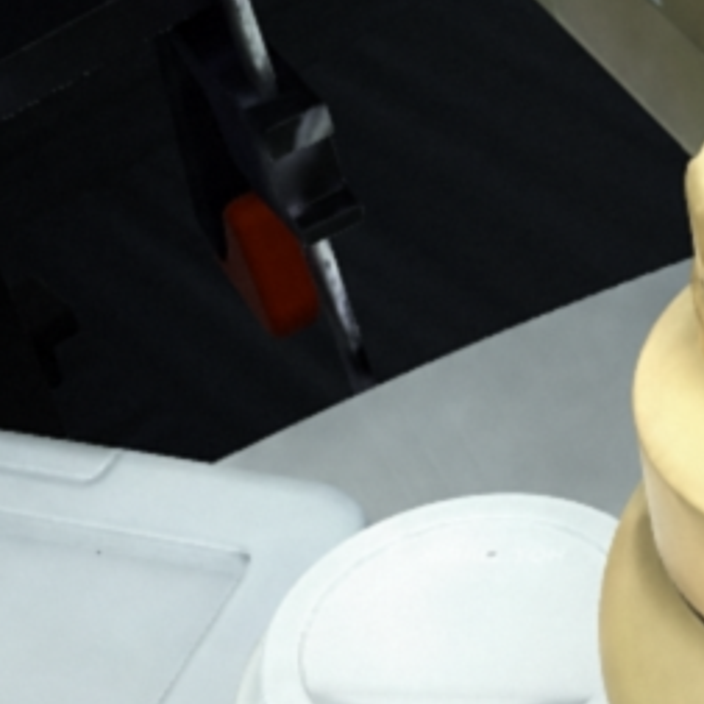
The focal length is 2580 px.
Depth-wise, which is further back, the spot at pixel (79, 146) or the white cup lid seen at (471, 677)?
the spot at pixel (79, 146)
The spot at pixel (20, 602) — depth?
58.1cm
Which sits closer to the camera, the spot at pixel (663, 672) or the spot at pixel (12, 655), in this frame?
the spot at pixel (663, 672)
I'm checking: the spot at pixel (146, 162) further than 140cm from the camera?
yes
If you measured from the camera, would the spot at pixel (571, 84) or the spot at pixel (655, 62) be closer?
the spot at pixel (655, 62)
